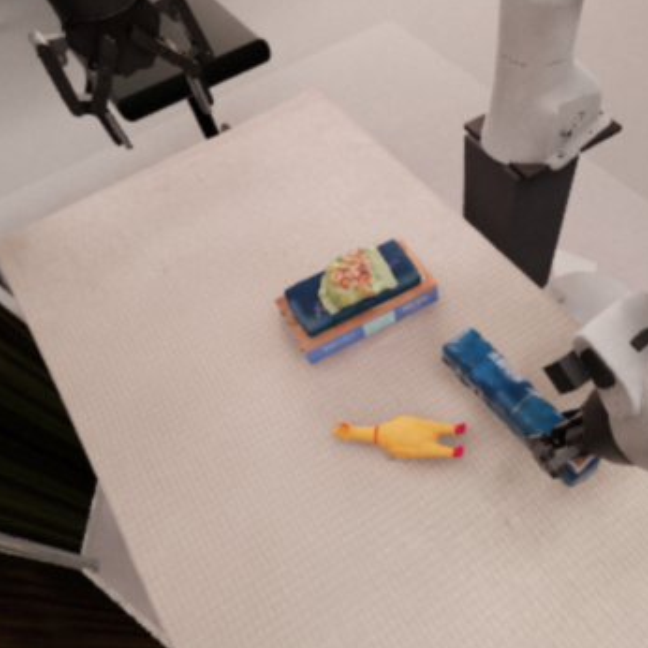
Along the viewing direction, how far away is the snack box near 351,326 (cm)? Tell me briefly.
About 64.4 cm.
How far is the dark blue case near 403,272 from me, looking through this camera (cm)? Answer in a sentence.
The depth is 65.5 cm.
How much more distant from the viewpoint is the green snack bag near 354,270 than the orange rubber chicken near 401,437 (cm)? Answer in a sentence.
I'd say 11.6 cm.
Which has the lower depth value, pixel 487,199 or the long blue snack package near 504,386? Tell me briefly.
Closer: the long blue snack package near 504,386
